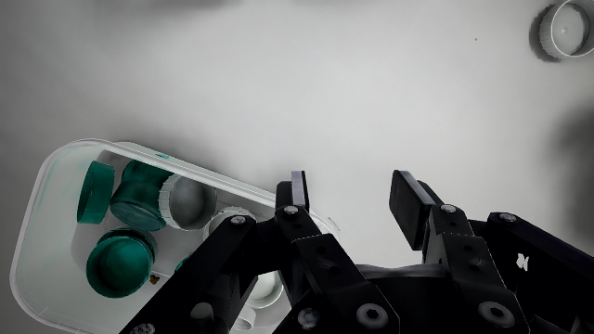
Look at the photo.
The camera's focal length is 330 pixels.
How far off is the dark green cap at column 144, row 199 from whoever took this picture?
20.6 centimetres.
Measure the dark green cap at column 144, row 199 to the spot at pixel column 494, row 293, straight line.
Estimated: 19.1 centimetres.
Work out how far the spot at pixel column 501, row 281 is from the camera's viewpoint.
I'd say 8.0 centimetres.
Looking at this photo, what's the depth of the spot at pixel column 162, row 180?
That's 23.7 centimetres.
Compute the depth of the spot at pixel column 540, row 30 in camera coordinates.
The spot at pixel column 540, row 30 sits about 23.8 centimetres away.
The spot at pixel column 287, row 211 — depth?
It's 11.9 centimetres away.
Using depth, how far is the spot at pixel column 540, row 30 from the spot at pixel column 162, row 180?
About 29.0 centimetres apart.
